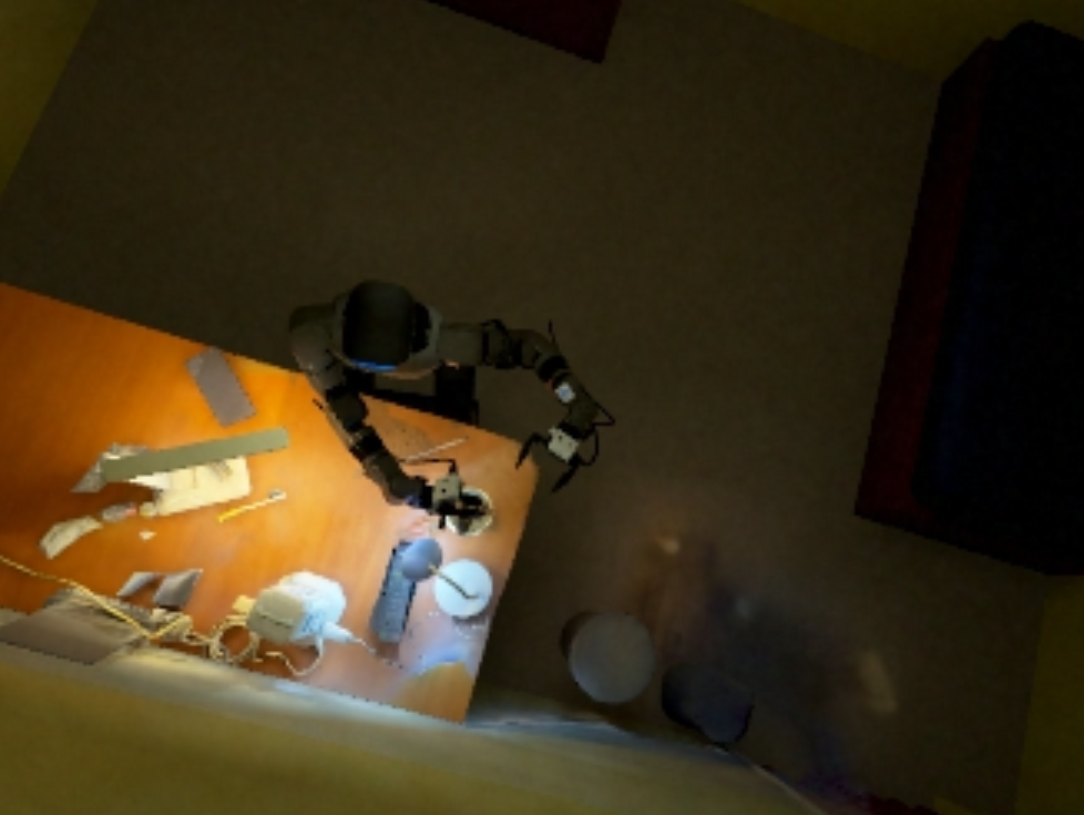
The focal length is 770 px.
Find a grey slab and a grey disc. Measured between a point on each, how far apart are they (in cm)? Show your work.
Grey slab: pixel (201, 367), depth ≈ 164.9 cm
Grey disc: pixel (623, 656), depth ≈ 200.7 cm
Difference across the image ≈ 115.6 cm
Depth difference = 200.7 - 164.9 = 35.8 cm
Total distance = √(difference across the image² + depth difference²) = √(115.6² + 35.8²) = 121.0 cm
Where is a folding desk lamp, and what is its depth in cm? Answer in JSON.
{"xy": [167, 480], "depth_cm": 156.9}
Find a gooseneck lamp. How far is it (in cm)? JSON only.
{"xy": [467, 583], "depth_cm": 165.7}
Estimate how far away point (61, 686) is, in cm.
112.0
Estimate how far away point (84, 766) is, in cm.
85.4
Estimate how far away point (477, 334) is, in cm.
144.7
